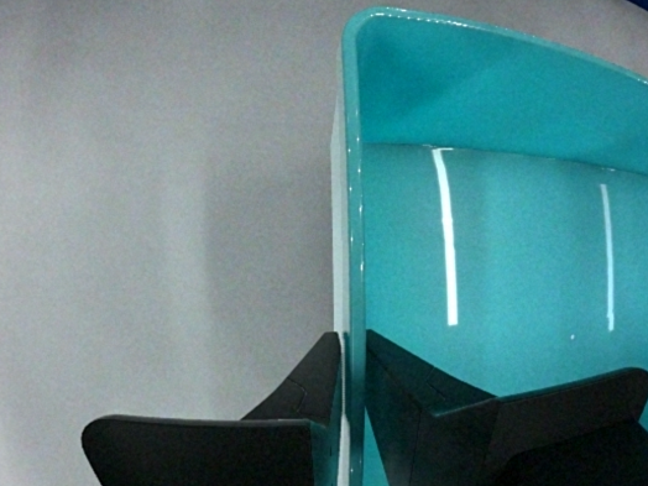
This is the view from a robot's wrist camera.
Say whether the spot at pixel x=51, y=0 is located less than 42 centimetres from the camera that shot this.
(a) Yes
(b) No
a
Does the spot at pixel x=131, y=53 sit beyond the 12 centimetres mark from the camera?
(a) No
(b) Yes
b
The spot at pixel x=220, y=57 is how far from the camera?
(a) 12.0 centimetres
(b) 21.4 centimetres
b
